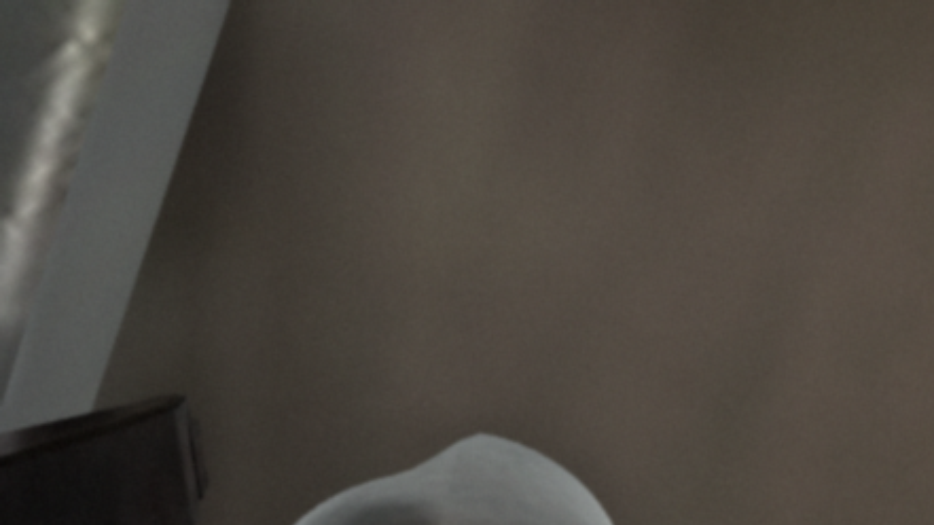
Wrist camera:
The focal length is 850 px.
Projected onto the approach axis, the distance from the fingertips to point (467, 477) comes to 2.5 cm.
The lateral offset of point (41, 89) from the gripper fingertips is 6.7 cm to the left.
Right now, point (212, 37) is 8.5 cm from the gripper tips.
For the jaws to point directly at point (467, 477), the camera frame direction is down.
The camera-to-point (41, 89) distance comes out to 10.1 cm.
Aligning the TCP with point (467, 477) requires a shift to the left.
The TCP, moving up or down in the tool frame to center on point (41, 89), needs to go 3.6 cm up.
